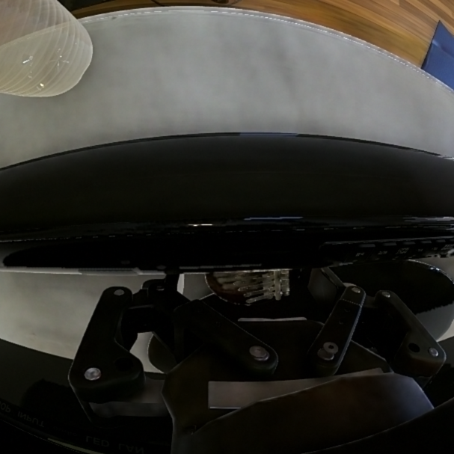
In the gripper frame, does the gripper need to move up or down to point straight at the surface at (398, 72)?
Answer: Up.
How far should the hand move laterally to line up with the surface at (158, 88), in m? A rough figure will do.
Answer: 0.06 meters to the left.
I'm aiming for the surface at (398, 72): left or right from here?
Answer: Right.
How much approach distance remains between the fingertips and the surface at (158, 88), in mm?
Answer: 11 millimeters.
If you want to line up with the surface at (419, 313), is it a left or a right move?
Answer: Right.
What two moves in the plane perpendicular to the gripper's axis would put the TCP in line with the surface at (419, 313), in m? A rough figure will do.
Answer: 0.22 meters to the right; 0.08 meters down.
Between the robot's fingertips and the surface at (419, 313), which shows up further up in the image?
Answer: The robot's fingertips.
